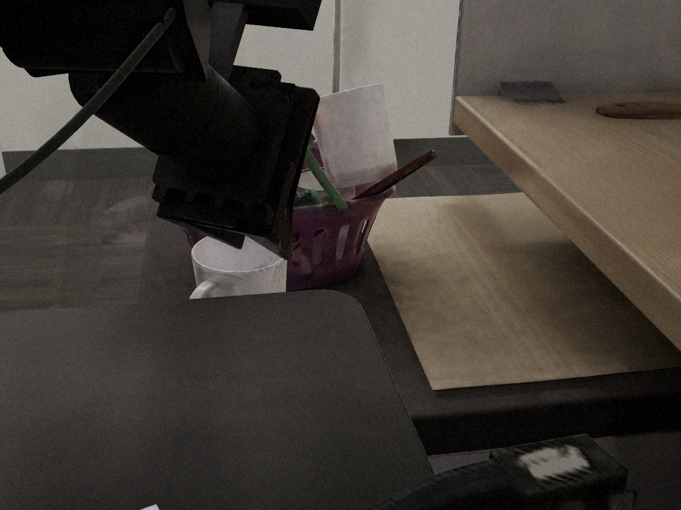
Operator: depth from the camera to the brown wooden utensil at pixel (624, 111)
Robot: 28.2 in.
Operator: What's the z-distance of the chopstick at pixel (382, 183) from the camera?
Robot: 25.1 in.
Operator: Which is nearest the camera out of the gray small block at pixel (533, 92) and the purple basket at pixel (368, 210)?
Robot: The purple basket.
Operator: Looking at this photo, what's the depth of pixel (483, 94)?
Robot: 30.4 in.
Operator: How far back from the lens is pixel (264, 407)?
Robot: 11.1 in.
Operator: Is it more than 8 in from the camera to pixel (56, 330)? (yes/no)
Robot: Yes.
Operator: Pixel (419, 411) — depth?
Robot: 20.9 in.
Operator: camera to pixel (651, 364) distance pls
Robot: 23.1 in.
